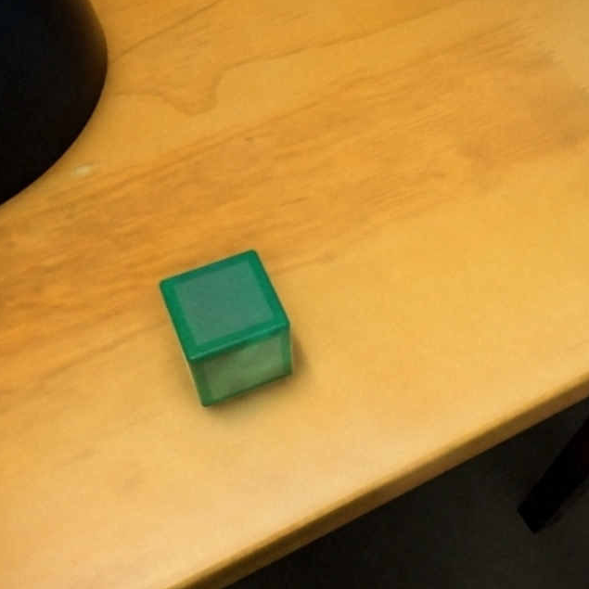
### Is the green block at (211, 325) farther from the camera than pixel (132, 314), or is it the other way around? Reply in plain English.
Pixel (132, 314), it's more distant.

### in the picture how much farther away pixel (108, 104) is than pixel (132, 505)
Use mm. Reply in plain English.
Approximately 84 mm.

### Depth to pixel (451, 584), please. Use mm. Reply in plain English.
Pixel (451, 584) sits about 878 mm away.

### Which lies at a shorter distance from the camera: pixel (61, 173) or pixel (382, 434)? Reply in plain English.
Pixel (382, 434) is closest.

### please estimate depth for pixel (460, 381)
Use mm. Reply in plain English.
214 mm.

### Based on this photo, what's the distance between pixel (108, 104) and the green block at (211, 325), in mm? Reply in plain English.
Roughly 129 mm.

